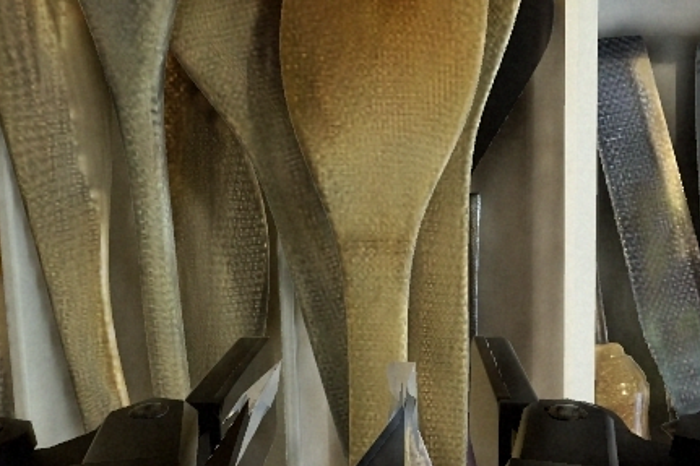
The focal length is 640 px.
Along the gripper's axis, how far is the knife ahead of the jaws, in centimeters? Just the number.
11.8
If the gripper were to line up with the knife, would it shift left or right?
right
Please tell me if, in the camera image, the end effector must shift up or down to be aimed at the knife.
up
